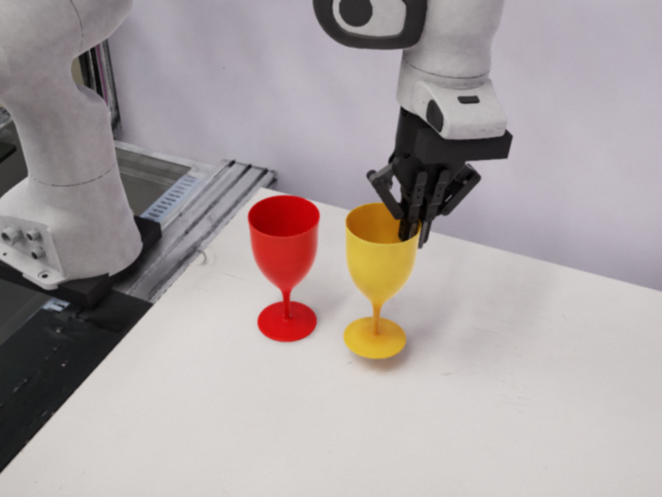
Operator: Could you estimate how far the spot at pixel x=524, y=99 is from the camera (centimetres)?
Robot: 115.6 cm.
Operator: What's the depth of the red wine glass at x=279, y=238 in this frame (centimetres)?
Robot: 97.4 cm.
Operator: Depth-wise, the spot at pixel x=653, y=324 or the spot at pixel x=500, y=458: which comes first?
Robot: The spot at pixel x=500, y=458.
